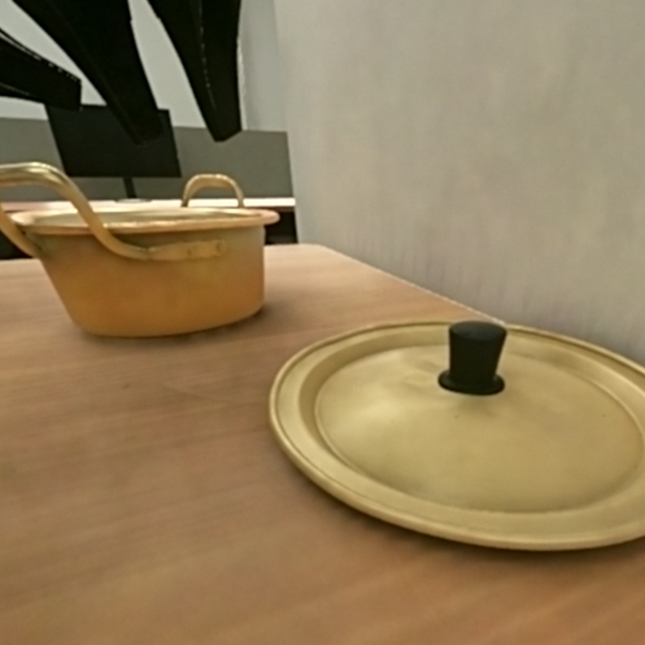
<question>Is it point column 465, row 496 or the gold pot lid at column 386, row 441 that's farther from the camera? Format: JSON</question>
<answer>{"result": "gold pot lid at column 386, row 441"}</answer>
<question>If I'm looking through this camera, how far away is point column 479, row 462 in mm? Format: JSON</question>
<answer>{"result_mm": 114}</answer>
<question>How far into the scene is point column 149, row 505, counting from the camera in mm? Format: JSON</question>
<answer>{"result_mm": 118}</answer>
<question>Calculate the distance from the gold pot lid at column 386, row 441 to point column 149, row 505. Measure in mm. Format: JSON</question>
<answer>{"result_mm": 77}</answer>
<question>Between point column 479, row 462 and point column 465, row 496, how far is it in mm? Format: JSON</question>
<answer>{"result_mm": 13}</answer>
<question>closer to camera: point column 18, row 267 or point column 552, row 81? Format: JSON</question>
<answer>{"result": "point column 552, row 81"}</answer>
<question>Measure the straight-line distance from point column 552, row 81 to point column 340, row 73. Measure in mm. Format: JSON</question>
<answer>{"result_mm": 334}</answer>
<question>Need to know how much deeper point column 340, row 73 is than point column 203, row 465. Measure in mm. Format: JSON</question>
<answer>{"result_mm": 381}</answer>
